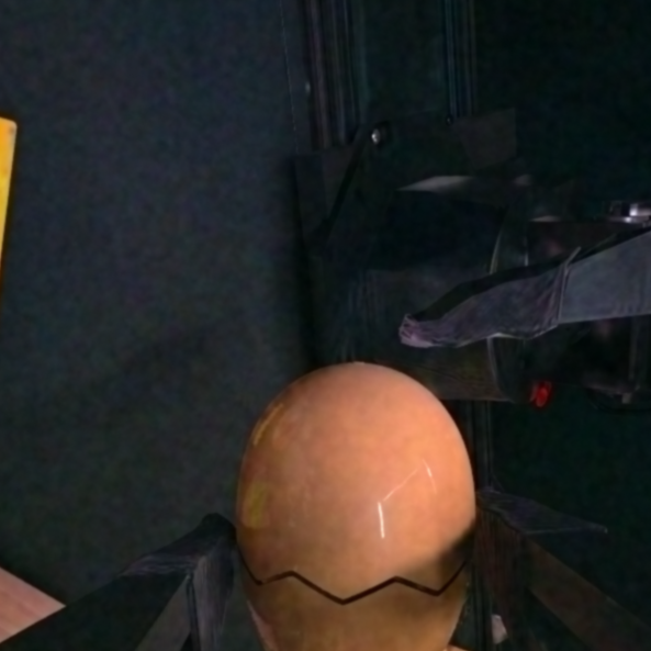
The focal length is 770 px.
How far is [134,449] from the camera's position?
0.342 meters

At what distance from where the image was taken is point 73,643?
0.092 meters

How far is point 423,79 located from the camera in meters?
0.536

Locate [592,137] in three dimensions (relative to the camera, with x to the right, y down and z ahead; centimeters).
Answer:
(20.8, -14.6, 59.7)

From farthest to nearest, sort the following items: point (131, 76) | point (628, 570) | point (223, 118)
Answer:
point (223, 118), point (131, 76), point (628, 570)

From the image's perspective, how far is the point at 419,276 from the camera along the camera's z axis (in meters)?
0.404

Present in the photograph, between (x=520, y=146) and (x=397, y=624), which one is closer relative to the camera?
(x=397, y=624)

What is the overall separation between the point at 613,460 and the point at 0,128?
537 mm

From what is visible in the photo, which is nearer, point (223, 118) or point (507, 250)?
point (223, 118)

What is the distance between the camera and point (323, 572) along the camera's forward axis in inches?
4.67

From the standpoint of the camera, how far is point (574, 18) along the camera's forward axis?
0.554 meters

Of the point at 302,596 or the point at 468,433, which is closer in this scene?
the point at 302,596

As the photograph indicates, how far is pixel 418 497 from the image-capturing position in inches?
4.73

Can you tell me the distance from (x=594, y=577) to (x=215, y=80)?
31.7cm

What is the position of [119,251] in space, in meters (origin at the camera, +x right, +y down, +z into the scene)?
(-0.087, -0.031, 0.325)

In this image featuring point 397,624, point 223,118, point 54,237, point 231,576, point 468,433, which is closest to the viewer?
point 397,624

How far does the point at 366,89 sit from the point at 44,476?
0.301 m

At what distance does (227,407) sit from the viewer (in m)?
0.392

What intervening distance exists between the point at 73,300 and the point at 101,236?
0.029 meters

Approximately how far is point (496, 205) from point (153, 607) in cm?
33.6

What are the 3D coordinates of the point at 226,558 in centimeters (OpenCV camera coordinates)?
(-1.8, 4.1, 13.8)

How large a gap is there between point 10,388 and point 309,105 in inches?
9.04

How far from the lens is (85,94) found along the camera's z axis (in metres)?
0.304
